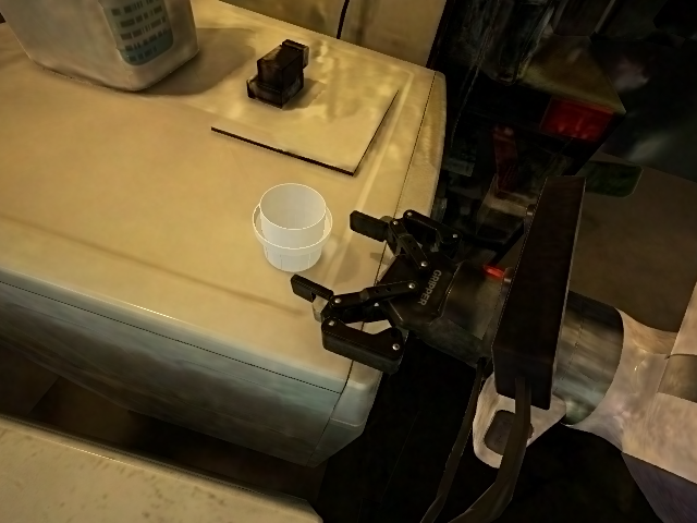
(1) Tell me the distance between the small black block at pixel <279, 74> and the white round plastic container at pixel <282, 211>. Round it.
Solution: The distance is about 0.26 m.
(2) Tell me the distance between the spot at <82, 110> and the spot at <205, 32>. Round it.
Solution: The distance is about 0.31 m.
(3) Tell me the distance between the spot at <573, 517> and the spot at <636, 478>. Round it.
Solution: The distance is about 1.38 m.
